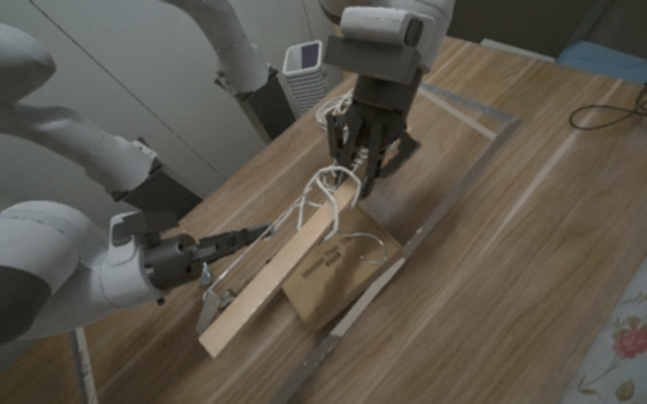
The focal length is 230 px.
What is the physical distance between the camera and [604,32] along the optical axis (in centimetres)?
125.0

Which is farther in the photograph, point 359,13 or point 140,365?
point 140,365

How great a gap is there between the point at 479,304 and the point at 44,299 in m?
0.565

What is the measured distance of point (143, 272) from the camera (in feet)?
1.010

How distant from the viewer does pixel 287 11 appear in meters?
1.329

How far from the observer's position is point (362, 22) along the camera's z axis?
0.675 ft

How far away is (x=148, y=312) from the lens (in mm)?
513

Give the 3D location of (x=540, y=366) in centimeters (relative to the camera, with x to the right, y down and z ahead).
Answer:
(31.1, 23.7, 33.4)

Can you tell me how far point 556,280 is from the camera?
0.375 meters

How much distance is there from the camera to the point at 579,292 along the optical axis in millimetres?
362

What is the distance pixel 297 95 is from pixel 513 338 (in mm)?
1450

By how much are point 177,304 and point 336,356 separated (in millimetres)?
359

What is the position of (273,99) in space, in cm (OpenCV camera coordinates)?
(-18.6, -38.4, 86.7)

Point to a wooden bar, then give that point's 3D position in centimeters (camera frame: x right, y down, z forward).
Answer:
(233, 308), at (-9.3, 10.9, 23.8)

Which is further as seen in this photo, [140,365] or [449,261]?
[140,365]

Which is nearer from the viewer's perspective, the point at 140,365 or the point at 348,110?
the point at 348,110

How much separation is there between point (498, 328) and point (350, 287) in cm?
23.8

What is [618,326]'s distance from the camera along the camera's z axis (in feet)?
1.057
